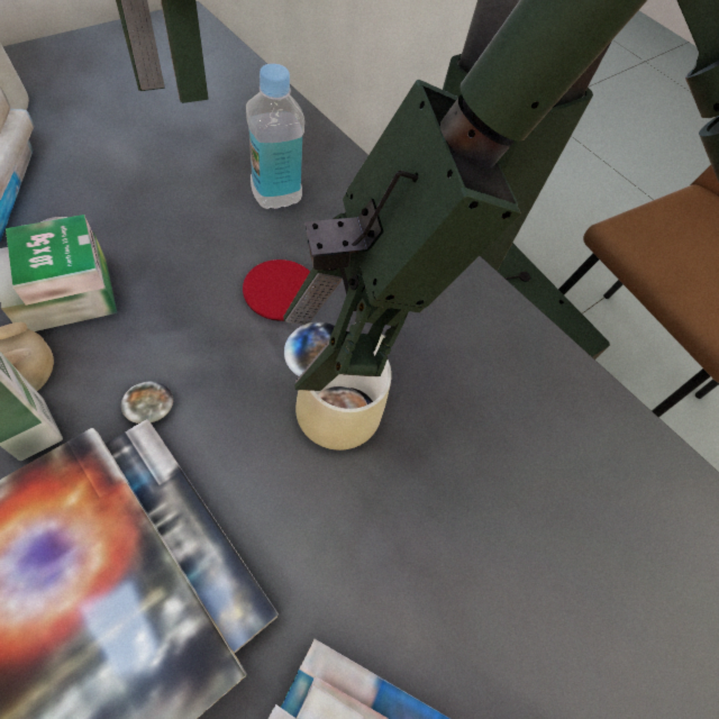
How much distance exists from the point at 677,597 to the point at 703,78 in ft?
1.503

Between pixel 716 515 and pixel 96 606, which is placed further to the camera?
pixel 716 515

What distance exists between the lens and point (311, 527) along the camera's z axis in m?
0.478

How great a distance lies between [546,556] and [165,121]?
0.733 m

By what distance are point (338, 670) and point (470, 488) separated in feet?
0.686

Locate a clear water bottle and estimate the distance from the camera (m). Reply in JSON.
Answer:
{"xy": [269, 161], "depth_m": 0.603}

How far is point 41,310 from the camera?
520 millimetres

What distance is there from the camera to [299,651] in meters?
0.427

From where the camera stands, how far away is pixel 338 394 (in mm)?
528

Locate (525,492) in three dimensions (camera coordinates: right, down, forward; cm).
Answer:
(16.7, 13.5, 52.2)

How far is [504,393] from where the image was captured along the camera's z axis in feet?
1.894

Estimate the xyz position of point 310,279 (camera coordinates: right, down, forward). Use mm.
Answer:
(-39, -64, 410)

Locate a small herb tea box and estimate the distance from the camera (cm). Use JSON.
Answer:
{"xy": [72, 267], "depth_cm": 49.8}

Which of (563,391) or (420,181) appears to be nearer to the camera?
(420,181)

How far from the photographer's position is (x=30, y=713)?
13.52 inches

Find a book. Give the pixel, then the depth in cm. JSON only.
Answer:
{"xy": [330, 661], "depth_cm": 38.8}

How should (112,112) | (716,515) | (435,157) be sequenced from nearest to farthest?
1. (435,157)
2. (716,515)
3. (112,112)

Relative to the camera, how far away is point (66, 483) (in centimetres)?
41.9

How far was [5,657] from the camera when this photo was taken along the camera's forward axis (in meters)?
0.357

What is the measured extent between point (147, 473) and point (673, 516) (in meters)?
0.518
